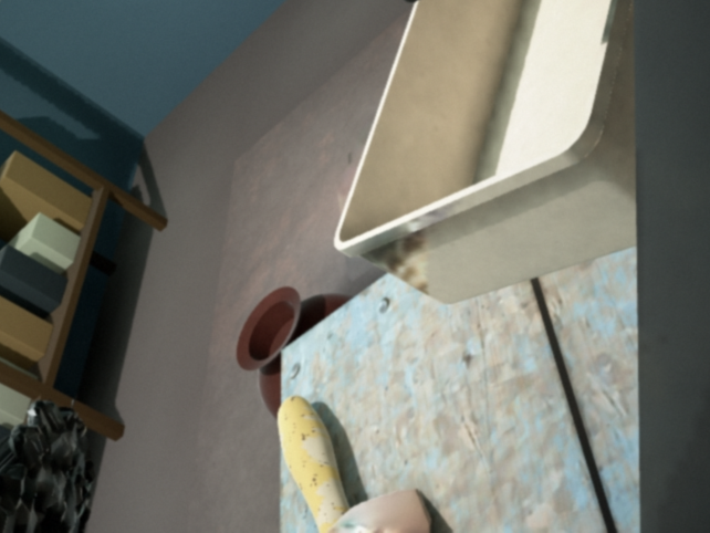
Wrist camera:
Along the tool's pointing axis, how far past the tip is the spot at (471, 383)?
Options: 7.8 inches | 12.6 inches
12.6 inches
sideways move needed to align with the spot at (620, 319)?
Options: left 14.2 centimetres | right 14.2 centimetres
right 14.2 centimetres
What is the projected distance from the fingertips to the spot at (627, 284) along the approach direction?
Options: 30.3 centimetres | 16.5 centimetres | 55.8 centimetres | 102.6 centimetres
30.3 centimetres
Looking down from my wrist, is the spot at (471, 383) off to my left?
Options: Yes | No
No
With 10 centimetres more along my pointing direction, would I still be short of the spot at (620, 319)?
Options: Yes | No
Yes
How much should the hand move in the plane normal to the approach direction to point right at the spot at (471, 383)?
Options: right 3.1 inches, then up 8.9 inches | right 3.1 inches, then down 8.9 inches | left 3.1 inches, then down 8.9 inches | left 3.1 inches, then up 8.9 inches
right 3.1 inches, then down 8.9 inches
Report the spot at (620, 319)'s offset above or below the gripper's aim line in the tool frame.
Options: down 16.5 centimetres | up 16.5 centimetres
down 16.5 centimetres
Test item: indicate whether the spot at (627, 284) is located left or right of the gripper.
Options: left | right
right
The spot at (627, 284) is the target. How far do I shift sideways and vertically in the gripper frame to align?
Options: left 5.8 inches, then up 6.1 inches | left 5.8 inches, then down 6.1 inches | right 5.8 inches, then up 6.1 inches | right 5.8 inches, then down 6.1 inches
right 5.8 inches, then down 6.1 inches
